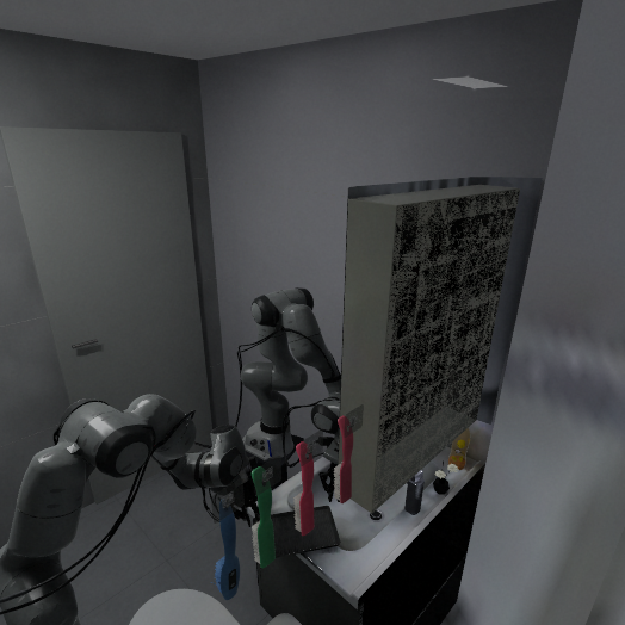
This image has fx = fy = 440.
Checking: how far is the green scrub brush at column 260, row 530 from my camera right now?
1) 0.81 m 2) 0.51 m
1
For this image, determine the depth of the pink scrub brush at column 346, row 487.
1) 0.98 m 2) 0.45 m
1
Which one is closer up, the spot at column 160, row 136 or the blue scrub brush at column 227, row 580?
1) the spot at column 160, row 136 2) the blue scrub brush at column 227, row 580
2
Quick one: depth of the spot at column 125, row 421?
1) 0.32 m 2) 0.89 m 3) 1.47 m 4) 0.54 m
2
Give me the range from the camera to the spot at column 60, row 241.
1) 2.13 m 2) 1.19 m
1
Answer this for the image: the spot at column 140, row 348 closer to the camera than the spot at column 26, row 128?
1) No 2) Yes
1
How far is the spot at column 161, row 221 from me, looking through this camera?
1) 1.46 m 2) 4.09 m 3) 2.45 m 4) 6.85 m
3
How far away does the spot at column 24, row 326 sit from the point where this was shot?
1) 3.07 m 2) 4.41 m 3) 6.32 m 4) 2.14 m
4
